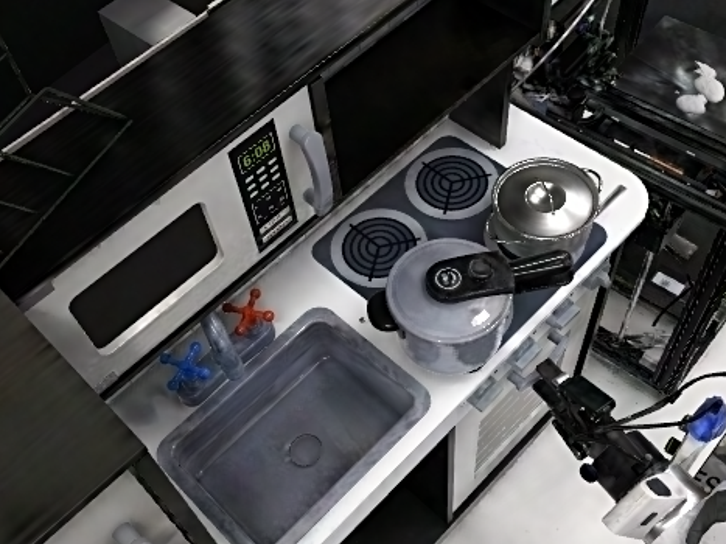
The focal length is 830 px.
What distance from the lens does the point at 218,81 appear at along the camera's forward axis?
64.9 cm

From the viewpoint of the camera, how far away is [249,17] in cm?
68.9

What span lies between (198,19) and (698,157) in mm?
754

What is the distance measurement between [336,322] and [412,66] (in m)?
0.294

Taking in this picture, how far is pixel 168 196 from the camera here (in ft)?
1.999

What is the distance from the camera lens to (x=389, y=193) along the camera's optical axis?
3.440ft

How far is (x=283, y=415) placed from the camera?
3.160ft

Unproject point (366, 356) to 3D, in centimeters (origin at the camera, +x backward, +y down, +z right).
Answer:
(-91.8, 9.4, 0.3)

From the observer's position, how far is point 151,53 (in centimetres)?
68.2

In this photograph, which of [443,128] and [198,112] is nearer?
[198,112]

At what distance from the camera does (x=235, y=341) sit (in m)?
0.918

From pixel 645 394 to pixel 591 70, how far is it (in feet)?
1.937

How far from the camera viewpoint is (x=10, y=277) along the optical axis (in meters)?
0.558

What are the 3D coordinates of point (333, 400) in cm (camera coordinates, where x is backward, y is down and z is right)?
(-96.9, 15.1, -3.5)

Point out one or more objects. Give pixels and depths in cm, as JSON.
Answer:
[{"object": "grey pot", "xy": [457, 355], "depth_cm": 84.8}, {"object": "grey cookware", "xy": [425, 303], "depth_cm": 83.9}, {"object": "silver cookware", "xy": [541, 213], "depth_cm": 93.8}]

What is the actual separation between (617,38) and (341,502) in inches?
40.69

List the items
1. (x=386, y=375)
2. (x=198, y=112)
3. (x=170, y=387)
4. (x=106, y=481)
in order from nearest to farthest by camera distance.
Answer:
(x=106, y=481)
(x=198, y=112)
(x=170, y=387)
(x=386, y=375)

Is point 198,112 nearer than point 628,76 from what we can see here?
Yes
